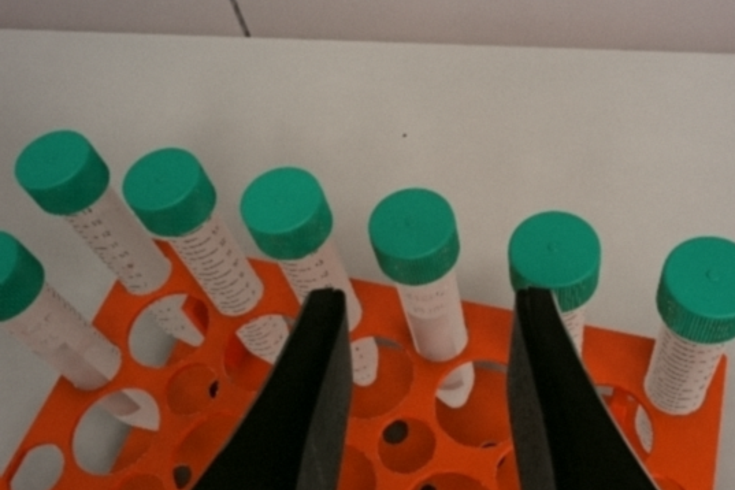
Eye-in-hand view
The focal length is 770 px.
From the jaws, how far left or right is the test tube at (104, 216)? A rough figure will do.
It's 10 centimetres to the left.
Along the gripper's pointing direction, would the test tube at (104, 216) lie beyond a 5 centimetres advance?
Yes.
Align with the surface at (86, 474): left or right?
Left for the surface at (86, 474).
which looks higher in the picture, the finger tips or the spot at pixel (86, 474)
In the picture, the finger tips appear higher than the spot at pixel (86, 474).
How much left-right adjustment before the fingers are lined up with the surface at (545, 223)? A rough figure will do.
3 centimetres to the right.
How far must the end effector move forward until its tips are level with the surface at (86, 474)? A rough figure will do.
3 centimetres or so.
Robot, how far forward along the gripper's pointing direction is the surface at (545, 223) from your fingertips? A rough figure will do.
5 centimetres.
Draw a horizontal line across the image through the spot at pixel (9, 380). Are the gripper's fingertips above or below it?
The gripper's fingertips appear above the spot at pixel (9, 380) in the image.
